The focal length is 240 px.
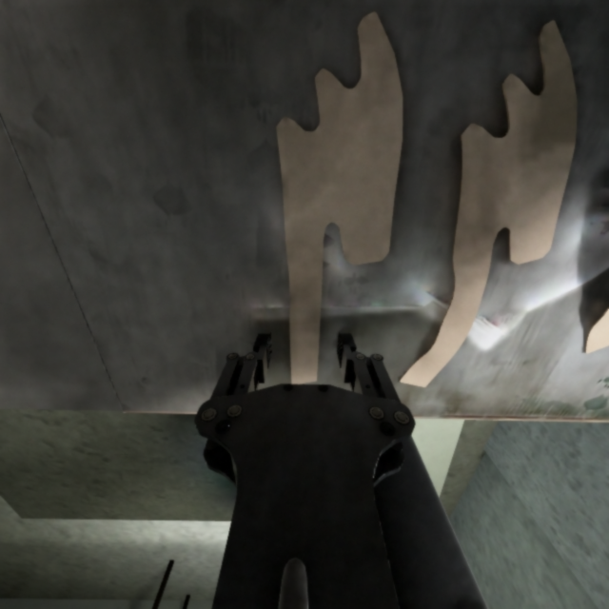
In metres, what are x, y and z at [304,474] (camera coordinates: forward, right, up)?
(0.077, 0.000, -0.056)

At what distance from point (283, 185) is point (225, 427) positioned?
0.13 metres

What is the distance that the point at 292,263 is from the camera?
0.17m

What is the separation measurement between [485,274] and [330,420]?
15.4cm

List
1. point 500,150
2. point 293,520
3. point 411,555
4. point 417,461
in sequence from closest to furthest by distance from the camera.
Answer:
1. point 293,520
2. point 500,150
3. point 411,555
4. point 417,461

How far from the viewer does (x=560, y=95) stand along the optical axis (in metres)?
0.13

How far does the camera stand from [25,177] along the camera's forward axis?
148 millimetres

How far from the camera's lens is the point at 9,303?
18.5 centimetres

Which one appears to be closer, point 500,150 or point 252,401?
point 252,401

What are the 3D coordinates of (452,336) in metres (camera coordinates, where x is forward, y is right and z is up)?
(0.189, 0.119, -0.026)

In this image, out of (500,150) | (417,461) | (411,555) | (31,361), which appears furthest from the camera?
(417,461)

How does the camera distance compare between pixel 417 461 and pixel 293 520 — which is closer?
pixel 293 520

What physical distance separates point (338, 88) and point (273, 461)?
17.8 cm

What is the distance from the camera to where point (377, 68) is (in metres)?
0.12

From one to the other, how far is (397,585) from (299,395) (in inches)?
12.01

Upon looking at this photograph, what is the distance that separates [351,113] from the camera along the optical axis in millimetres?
130

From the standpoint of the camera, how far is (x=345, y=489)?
74mm

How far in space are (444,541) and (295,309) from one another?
1.091ft

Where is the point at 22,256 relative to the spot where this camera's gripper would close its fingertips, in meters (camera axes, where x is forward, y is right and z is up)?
(0.002, -0.202, 0.061)

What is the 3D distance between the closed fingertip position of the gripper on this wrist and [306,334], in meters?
0.02

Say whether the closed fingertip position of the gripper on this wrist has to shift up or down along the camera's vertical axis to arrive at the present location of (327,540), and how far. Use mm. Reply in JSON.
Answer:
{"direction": "down", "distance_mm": 36}

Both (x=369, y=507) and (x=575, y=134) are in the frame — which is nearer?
(x=369, y=507)

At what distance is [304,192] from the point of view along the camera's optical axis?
14.5cm

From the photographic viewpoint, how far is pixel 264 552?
0.198 ft

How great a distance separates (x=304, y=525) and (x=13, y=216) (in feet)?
0.81

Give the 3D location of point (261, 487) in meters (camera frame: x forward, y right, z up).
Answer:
(0.074, -0.013, -0.057)

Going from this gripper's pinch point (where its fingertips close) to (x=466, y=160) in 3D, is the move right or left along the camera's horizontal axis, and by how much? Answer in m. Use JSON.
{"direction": "right", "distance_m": 0.090}
